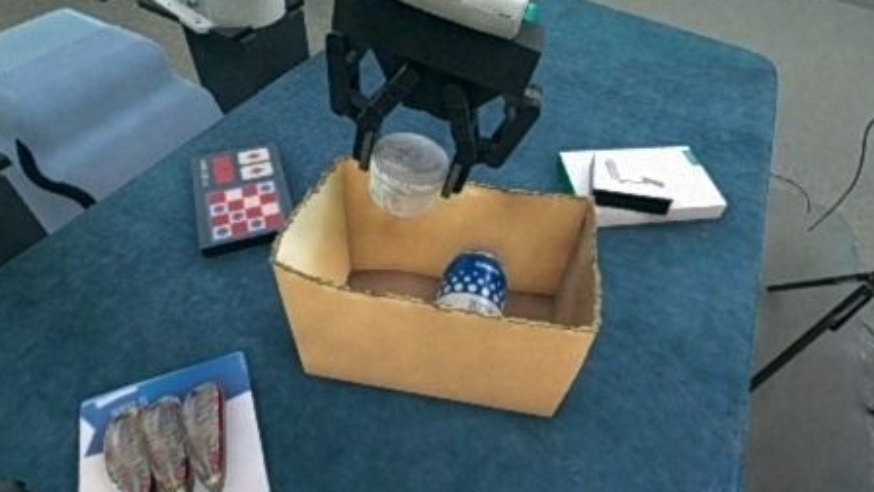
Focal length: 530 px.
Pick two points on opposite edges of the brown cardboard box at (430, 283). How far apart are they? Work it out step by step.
Real size ≈ 24.8 cm
Opposite edges: (269, 257), (600, 311)
Apparent size = √((600 - 269)² + (311 - 257)²) = 335 px
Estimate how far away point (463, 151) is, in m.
0.35
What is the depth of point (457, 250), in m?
0.52
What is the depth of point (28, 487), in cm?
39.2
